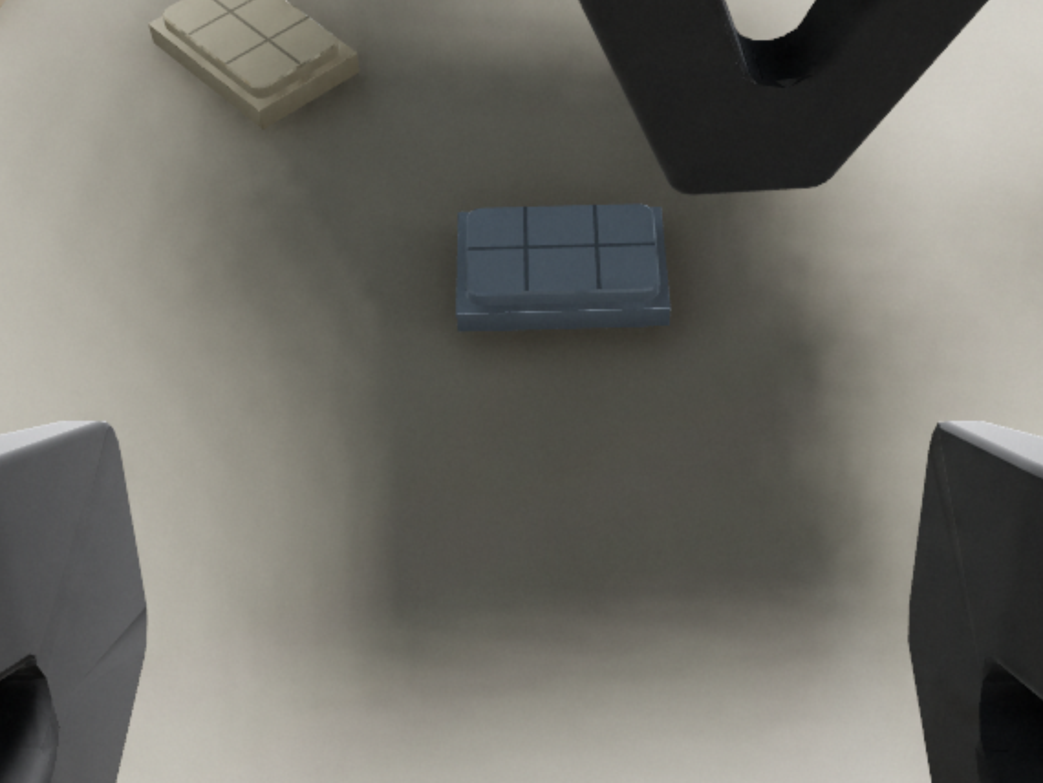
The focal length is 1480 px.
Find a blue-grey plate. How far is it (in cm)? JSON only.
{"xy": [507, 258], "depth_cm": 16.6}
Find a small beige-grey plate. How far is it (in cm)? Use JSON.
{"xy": [215, 22], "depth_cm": 19.1}
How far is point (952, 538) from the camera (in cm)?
7.5
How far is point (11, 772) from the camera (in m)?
0.069
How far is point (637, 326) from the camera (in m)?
0.166
